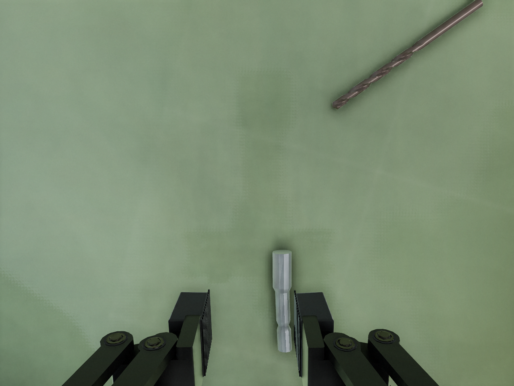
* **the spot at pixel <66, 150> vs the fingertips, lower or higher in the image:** higher
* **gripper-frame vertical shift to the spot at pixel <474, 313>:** down 1.5 centimetres
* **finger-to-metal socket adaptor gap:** 2.3 centimetres
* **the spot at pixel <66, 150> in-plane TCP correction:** left 6.8 centimetres, up 4.5 centimetres
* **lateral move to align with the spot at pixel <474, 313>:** right 8.3 centimetres
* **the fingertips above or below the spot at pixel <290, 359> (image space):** above
